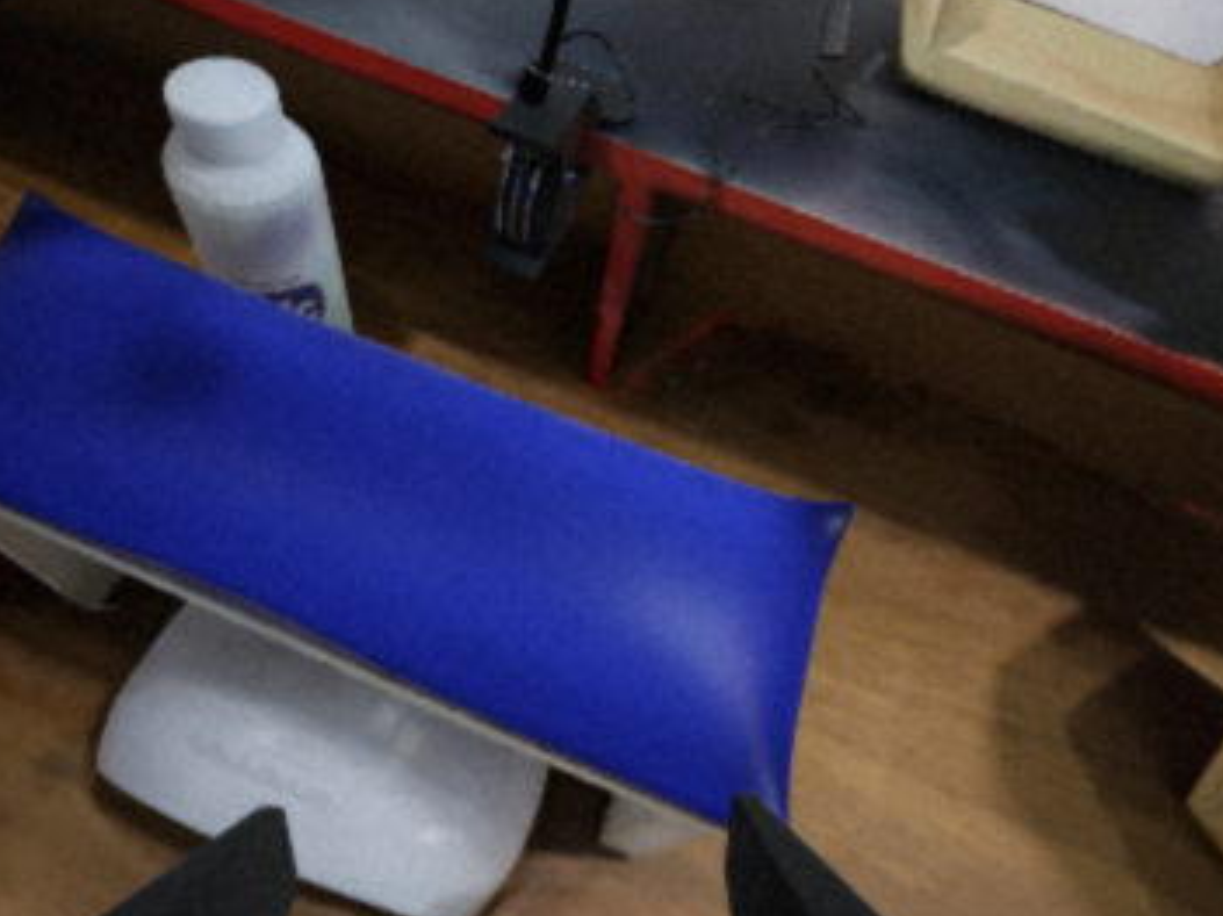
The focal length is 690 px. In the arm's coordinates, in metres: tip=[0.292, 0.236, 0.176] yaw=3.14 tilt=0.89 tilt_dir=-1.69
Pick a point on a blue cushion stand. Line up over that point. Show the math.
Blue cushion stand: at (583, 555)
Spot straight below the gripper: (482, 876)
Offset right in the image ≈ 0.022 m
Offset up in the image ≈ 0.077 m
Image right, in the arm's axes = (cos(yaw), sin(yaw)) = (cos(3.14), sin(3.14)) = (-1.000, 0.002)
Image up, in the arm's axes = (-sin(yaw), cos(yaw)) = (-0.002, -1.000)
Move = offset right × image right + offset up × image up = 0.022 × (-1.000, 0.002) + 0.077 × (-0.002, -1.000) = (-0.022, -0.077) m
New position = tip + move = (0.292, 0.236) + (-0.022, -0.077) = (0.270, 0.159) m
Length of the move = √((-0.022)² + (-0.077)²) = 0.080 m
Already lined up (within 0.02 m)? 0.080 ≥ 0.02, so no
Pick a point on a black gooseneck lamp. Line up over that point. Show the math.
Black gooseneck lamp: at (552, 88)
Spot straight below the gripper: (482, 876)
Offset right in the image ≈ 0.008 m
Offset up in the image ≈ 0.267 m
Image right, in the arm's axes = (cos(yaw), sin(yaw)) = (cos(3.14), sin(3.14)) = (-1.000, 0.002)
Image up, in the arm's axes = (-sin(yaw), cos(yaw)) = (-0.002, -1.000)
Move = offset right × image right + offset up × image up = 0.008 × (-1.000, 0.002) + 0.267 × (-0.002, -1.000) = (-0.009, -0.267) m
New position = tip + move = (0.292, 0.236) + (-0.009, -0.267) = (0.283, -0.031) m
Length of the move = √((-0.009)² + (-0.267)²) = 0.267 m
Already lined up (within 0.02 m)? 0.267 ≥ 0.02, so no
